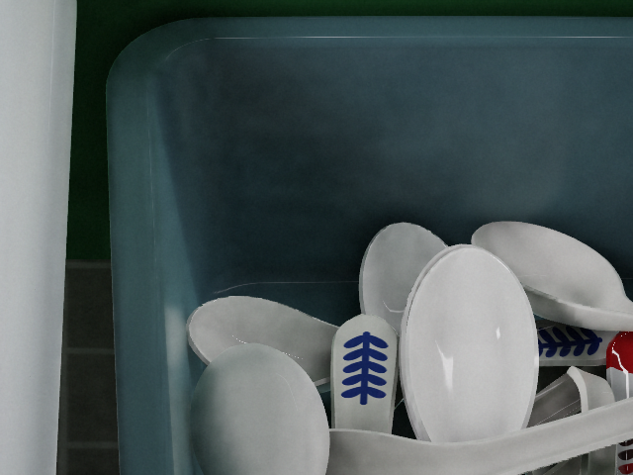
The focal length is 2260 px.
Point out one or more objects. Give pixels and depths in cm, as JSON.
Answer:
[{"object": "white spoon", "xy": [451, 373], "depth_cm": 67.6}]

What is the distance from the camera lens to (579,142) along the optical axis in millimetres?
736

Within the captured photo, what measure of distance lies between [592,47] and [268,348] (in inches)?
5.81

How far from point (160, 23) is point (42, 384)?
0.21 metres

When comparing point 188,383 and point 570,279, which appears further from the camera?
point 570,279

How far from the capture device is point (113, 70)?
2.258ft

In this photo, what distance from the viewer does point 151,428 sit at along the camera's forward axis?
0.59 metres

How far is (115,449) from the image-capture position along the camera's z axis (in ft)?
2.31

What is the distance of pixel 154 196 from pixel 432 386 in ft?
0.33

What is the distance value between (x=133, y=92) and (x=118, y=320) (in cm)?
9.0

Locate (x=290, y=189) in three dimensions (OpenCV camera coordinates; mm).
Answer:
(-9, -16, 735)

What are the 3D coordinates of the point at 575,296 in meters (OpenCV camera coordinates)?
(0.083, 0.019, 0.721)

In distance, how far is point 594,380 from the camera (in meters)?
0.67

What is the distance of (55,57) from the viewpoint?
0.61 m

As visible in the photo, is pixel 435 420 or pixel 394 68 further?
pixel 394 68

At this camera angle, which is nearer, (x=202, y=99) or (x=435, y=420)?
(x=435, y=420)

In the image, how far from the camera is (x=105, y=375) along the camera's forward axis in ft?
2.38

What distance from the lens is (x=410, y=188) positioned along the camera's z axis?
740 mm
